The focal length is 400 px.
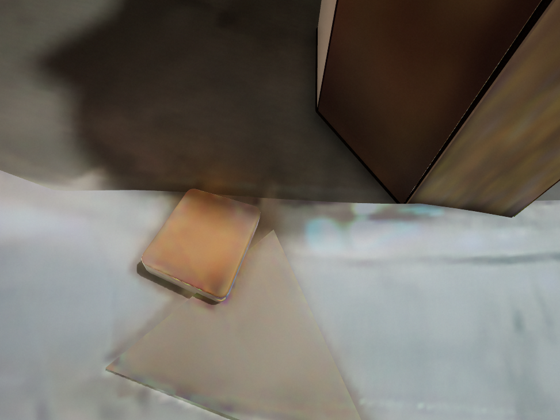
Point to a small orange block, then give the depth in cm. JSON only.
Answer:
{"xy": [196, 250], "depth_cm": 13.8}

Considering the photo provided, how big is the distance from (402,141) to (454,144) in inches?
0.89

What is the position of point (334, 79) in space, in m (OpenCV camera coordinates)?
(0.023, -0.056, 0.172)

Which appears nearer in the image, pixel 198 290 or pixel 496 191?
pixel 198 290

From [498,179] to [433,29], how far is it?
70mm

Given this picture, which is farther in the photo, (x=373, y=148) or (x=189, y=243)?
(x=373, y=148)

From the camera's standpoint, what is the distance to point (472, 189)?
0.545 feet

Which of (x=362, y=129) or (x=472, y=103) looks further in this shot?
(x=362, y=129)

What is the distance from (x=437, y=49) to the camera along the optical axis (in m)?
0.125

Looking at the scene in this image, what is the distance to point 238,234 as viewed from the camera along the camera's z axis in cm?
14.2

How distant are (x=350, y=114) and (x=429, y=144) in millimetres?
41

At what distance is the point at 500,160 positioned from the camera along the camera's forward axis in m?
0.150

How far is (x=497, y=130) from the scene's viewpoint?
13.7 centimetres

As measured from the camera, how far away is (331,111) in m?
0.186

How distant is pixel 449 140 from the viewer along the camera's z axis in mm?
142

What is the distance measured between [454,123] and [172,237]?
4.06 inches

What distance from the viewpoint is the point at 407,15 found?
127 millimetres

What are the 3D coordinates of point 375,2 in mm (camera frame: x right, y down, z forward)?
(32, -69, 133)
